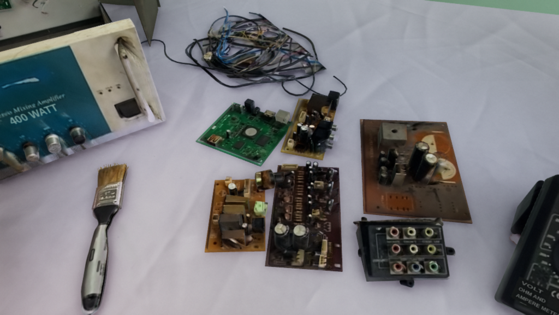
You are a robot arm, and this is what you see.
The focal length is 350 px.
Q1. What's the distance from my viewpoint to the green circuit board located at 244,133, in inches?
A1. 18.8

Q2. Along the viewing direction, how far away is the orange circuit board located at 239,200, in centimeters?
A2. 37.9

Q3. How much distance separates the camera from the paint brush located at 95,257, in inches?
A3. 13.7

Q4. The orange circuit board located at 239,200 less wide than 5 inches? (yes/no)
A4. Yes

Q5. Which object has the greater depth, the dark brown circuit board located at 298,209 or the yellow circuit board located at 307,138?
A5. yellow circuit board

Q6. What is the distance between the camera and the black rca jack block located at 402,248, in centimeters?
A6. 33.6

